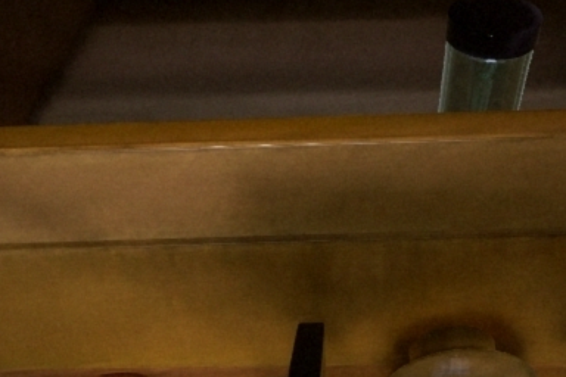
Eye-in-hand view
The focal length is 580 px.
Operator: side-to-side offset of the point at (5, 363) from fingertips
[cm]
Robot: 13.7 cm left
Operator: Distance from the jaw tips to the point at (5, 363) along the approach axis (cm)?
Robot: around 1.0 cm
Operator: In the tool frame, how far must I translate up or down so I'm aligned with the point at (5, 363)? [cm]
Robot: 1.3 cm down
